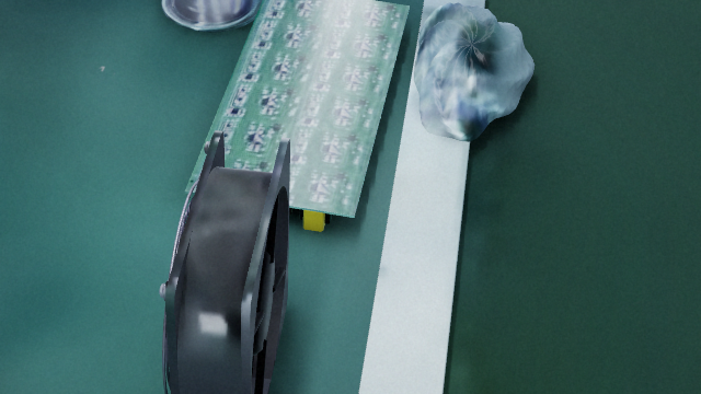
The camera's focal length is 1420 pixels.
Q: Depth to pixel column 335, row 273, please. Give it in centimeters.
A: Maybe 79.6 cm.
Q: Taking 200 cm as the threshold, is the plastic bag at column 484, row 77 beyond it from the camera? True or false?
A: false
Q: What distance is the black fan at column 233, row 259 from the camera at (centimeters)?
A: I'd estimate 63.5 cm.
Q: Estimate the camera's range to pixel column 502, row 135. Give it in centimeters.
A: 91.4 cm.
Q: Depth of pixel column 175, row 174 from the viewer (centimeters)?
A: The camera is 85.4 cm from pixel column 175, row 174.
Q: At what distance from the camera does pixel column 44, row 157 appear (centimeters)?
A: Approximately 86.1 cm.
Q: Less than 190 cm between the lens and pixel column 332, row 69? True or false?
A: true
